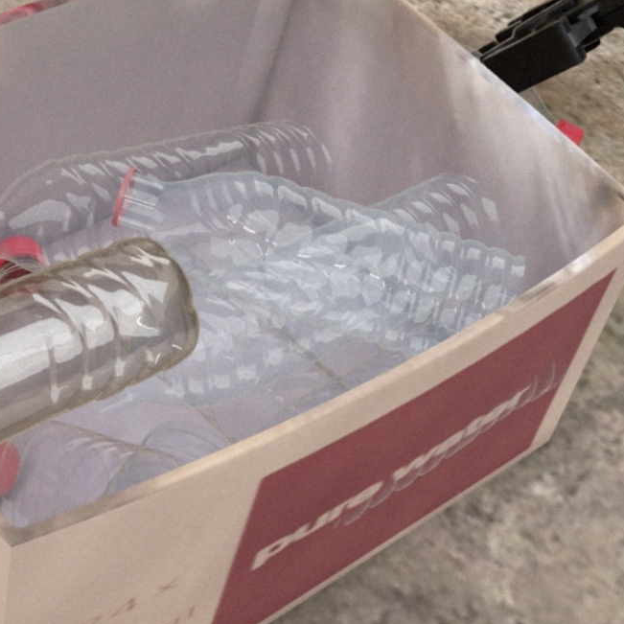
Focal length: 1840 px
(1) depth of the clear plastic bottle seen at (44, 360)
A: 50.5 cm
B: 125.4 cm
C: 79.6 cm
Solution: C
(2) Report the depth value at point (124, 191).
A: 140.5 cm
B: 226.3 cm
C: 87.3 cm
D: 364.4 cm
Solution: C
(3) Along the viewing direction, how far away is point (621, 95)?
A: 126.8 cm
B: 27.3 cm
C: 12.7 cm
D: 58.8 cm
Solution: A
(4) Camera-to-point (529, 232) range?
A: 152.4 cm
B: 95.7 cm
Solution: B
